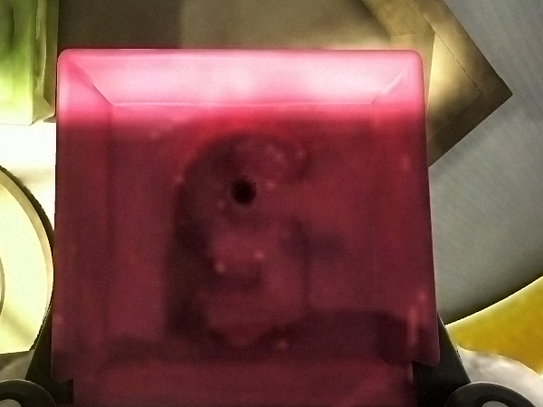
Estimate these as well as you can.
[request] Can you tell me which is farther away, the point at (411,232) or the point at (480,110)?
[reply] point at (480,110)
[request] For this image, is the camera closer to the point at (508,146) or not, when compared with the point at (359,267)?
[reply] no
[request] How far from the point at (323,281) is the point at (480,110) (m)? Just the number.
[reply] 0.18
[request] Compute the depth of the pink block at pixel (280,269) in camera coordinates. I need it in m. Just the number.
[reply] 0.10
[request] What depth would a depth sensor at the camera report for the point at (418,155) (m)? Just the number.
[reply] 0.10
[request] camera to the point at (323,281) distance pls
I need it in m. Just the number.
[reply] 0.10
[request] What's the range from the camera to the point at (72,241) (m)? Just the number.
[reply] 0.09
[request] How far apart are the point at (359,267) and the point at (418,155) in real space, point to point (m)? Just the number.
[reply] 0.02
